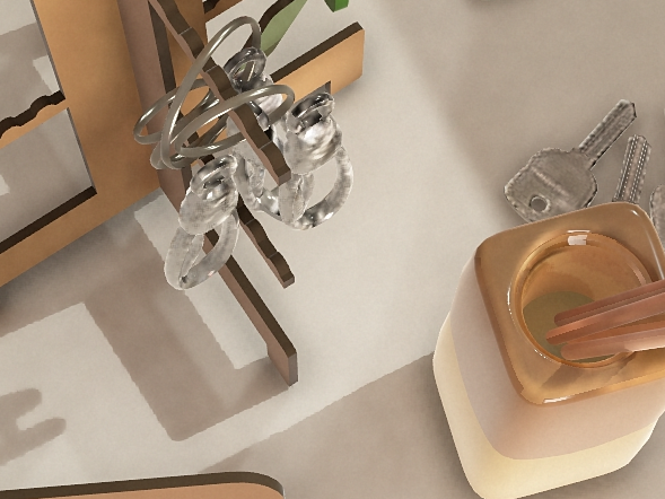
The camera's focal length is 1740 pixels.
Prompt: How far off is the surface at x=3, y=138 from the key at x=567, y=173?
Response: 17.0 cm

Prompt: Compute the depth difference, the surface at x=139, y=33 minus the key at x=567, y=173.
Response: -12.0 cm

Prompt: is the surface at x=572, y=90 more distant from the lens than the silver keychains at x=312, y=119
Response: Yes

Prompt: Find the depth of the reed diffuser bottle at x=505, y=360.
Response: 37.6 cm

